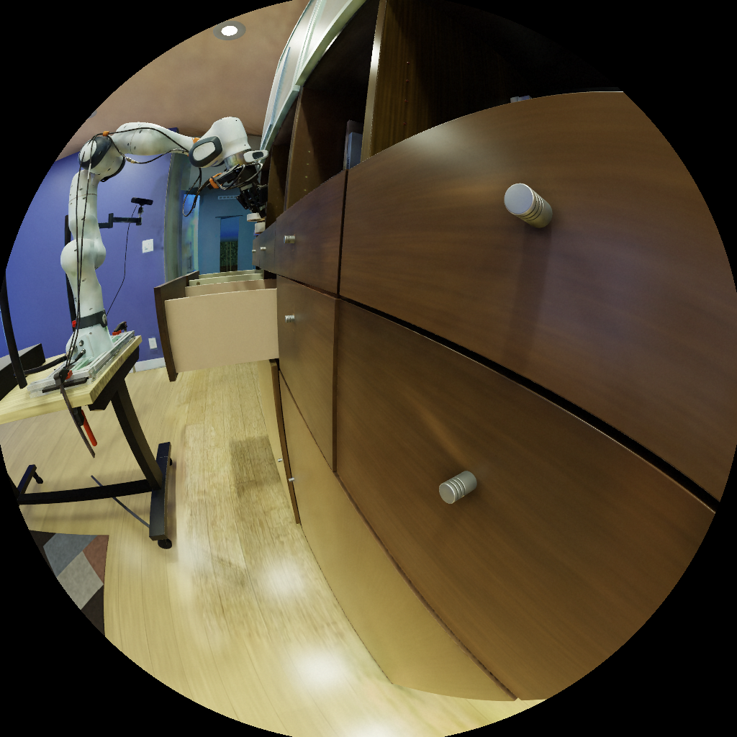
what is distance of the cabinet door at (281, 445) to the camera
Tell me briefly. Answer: Approximately 722 millimetres.
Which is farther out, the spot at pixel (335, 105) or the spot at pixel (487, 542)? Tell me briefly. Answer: The spot at pixel (335, 105), I'd say.
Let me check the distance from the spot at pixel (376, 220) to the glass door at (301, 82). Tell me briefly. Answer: Looks like 569 millimetres.
